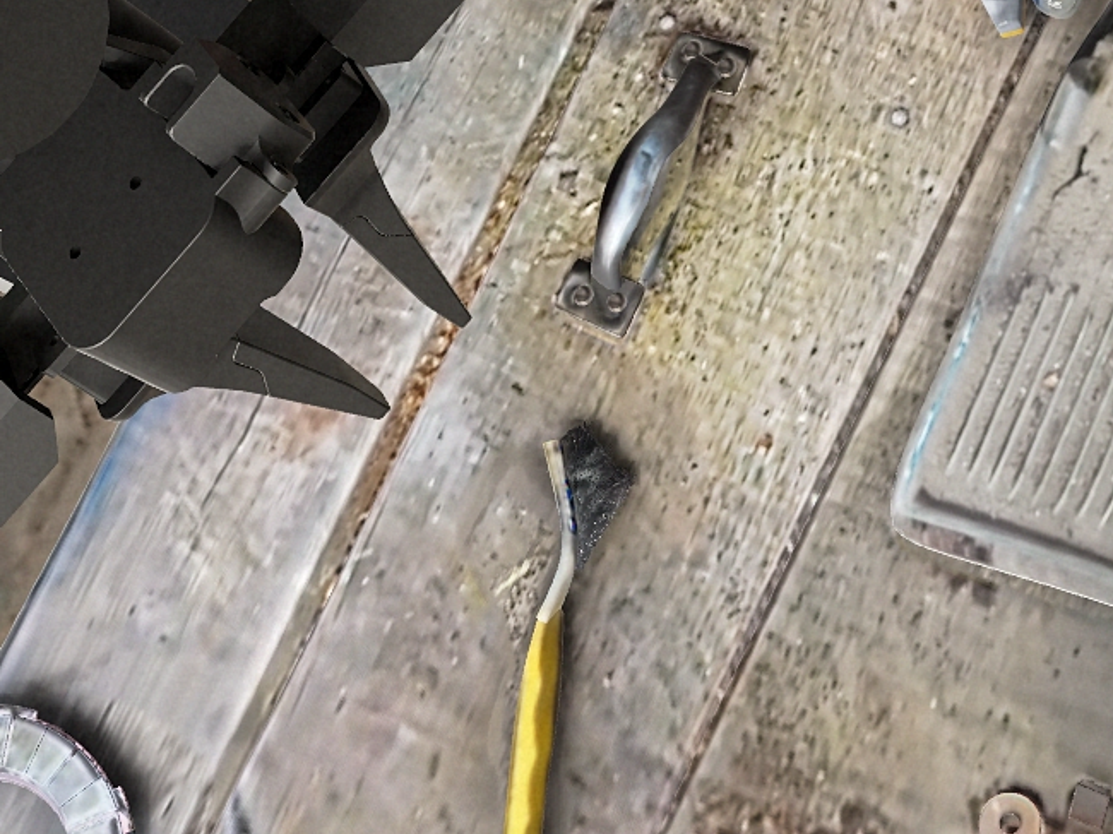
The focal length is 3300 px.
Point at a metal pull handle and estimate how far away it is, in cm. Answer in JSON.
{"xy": [612, 309], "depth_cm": 102.2}
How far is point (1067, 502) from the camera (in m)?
0.966
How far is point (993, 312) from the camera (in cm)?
98.5
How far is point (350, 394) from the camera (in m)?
0.809
